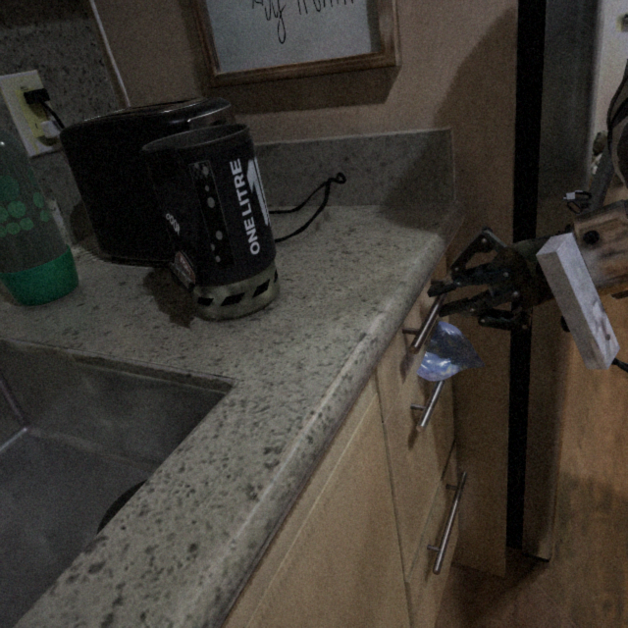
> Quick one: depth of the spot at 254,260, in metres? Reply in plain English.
It's roughly 0.500 m from the lens.
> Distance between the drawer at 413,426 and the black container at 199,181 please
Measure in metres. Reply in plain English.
It comes to 0.439 m.
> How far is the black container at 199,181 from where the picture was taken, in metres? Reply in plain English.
Somewhere near 0.448 m.
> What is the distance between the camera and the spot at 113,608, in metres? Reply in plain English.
Around 0.269 m.
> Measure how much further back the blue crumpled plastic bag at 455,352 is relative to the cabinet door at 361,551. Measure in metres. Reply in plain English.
by 0.175 m
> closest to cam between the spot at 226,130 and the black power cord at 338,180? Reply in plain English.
The spot at 226,130.
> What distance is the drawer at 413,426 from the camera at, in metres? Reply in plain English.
Roughly 0.697 m from the viewpoint.
